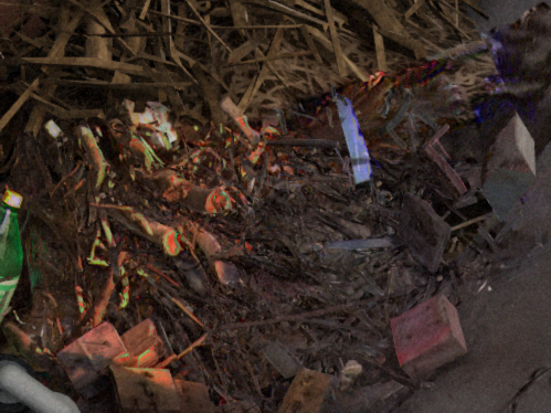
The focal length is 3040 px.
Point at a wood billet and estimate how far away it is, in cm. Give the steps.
Position in the image: (89, 361)
Edge pixels: (68, 377), (123, 344)
Size in the image = √((123 - 68)² + (377 - 344)²) = 64 px
Physical size ≈ 9.0 cm
Distance from the camera = focal length × physical size / size in the image = 3040 × 9.0 / 64 = 427.5 cm
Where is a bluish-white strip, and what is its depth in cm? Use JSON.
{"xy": [350, 120], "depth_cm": 439.1}
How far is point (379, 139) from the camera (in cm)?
457.7
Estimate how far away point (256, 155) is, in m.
4.571
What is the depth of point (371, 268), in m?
4.470
